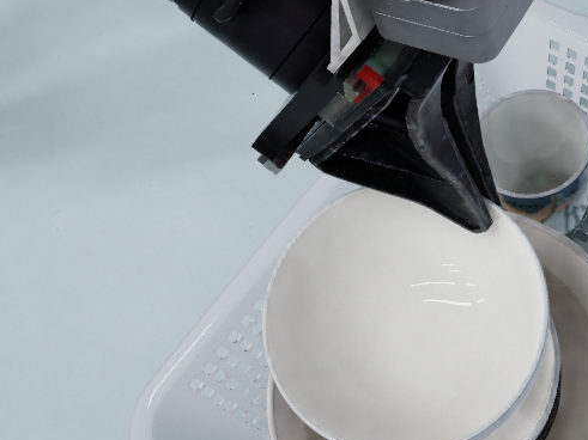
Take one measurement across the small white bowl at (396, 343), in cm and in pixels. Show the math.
Actual size ≈ 12.0 cm
Edge pixels: (262, 315), (548, 338)
Apparent size = √((548 − 262)² + (338 − 315)²) = 287 px
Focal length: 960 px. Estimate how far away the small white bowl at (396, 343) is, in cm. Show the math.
Distance from the camera = focal length × actual size ÷ apparent size = 960 × 12.0 ÷ 287 = 40.1 cm
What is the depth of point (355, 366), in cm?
43.6
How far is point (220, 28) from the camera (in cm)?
34.6
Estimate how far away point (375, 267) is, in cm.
45.0
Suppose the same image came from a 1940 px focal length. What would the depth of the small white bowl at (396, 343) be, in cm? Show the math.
Distance from the camera = focal length × actual size ÷ apparent size = 1940 × 12.0 ÷ 287 = 81.1 cm
